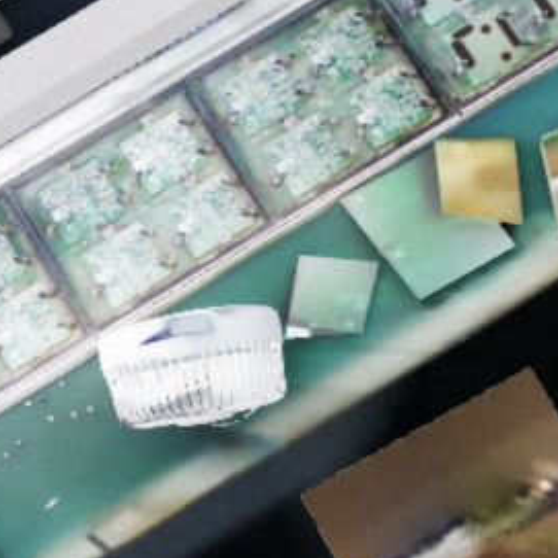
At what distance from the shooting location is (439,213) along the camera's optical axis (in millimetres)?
2085

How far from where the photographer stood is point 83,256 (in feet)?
7.071

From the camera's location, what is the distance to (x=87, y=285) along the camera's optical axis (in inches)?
84.35

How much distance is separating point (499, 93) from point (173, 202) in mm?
509

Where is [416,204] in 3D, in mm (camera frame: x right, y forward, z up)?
(201, 2093, 108)

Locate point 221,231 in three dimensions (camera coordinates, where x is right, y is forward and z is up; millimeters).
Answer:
(-84, 2141, 69)

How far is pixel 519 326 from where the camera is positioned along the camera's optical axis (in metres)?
2.805

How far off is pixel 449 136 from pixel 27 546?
0.854 meters

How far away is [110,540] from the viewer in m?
2.026

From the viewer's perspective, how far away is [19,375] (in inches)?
83.34

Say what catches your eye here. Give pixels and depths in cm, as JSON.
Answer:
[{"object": "white desk fan", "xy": [190, 373], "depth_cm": 184.3}]

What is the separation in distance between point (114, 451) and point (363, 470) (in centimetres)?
38.8

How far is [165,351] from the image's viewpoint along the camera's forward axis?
1837 millimetres

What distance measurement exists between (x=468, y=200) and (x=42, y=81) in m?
1.087

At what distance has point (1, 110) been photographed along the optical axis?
1077 millimetres
